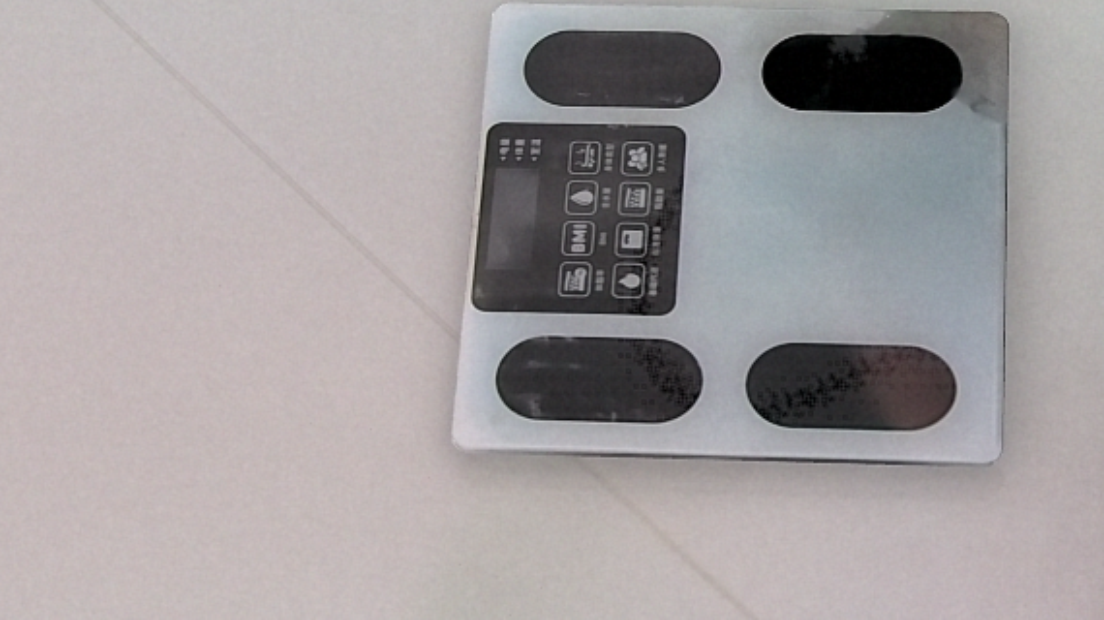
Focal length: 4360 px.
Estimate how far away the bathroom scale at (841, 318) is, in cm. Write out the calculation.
Physical size ≈ 26.1 cm
Edge pixels: (471, 225), (1006, 240)
Size in pixels = √((1006 − 471)² + (240 − 225)²) = 535 px
Distance from the camera = focal length × physical size ÷ size in pixels = 4360 × 26.1 ÷ 535 = 212.7 cm
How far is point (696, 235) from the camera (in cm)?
212.6
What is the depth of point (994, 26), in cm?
218.3
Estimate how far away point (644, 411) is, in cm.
207.2
